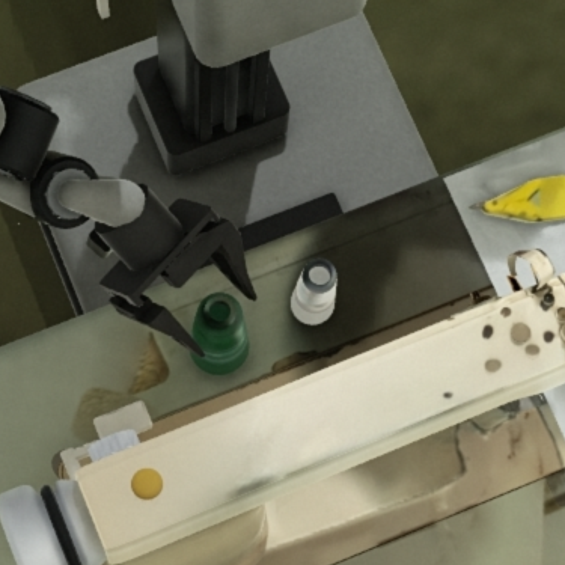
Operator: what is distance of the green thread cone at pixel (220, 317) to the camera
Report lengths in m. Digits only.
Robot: 1.59
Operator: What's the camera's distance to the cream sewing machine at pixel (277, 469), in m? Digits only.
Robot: 1.44
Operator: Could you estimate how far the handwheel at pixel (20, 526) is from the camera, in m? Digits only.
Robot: 1.43
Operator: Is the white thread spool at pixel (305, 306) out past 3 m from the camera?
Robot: No.
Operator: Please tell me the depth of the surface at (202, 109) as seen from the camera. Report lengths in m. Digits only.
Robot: 2.11
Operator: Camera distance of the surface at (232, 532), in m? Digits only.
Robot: 1.55
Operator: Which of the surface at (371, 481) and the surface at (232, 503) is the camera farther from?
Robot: surface at (371, 481)
